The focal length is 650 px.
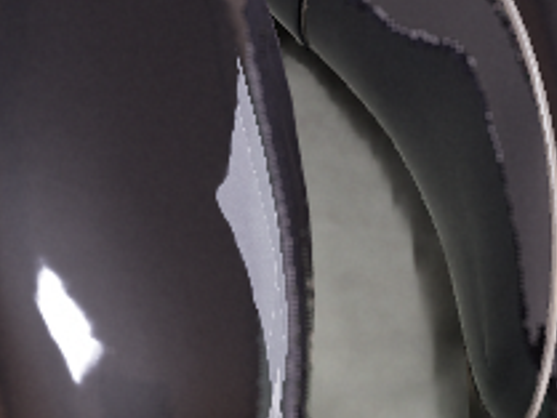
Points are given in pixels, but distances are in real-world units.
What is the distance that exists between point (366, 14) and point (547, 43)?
0.050 meters

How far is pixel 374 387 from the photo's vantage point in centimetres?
16.3

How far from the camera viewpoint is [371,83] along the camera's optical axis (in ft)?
0.532

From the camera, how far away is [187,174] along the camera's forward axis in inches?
2.66

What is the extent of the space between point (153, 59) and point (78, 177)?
0.056 feet

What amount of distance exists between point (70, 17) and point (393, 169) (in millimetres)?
136

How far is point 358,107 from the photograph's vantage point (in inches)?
7.70

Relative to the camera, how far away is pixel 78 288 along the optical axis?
2.37 inches

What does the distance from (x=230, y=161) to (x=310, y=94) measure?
12.3cm

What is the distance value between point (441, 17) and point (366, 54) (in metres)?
0.030

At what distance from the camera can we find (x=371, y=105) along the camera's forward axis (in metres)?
0.171

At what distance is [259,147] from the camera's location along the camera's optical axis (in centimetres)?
7.3

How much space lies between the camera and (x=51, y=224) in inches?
2.42

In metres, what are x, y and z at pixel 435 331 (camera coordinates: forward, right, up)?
(0.178, 0.045, -0.034)

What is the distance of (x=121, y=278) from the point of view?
0.061 meters

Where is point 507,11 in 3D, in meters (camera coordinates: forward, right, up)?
(0.113, 0.044, 0.036)

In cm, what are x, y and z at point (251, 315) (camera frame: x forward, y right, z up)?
(6.4, -0.3, -1.1)

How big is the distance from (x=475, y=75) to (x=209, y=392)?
8.9cm
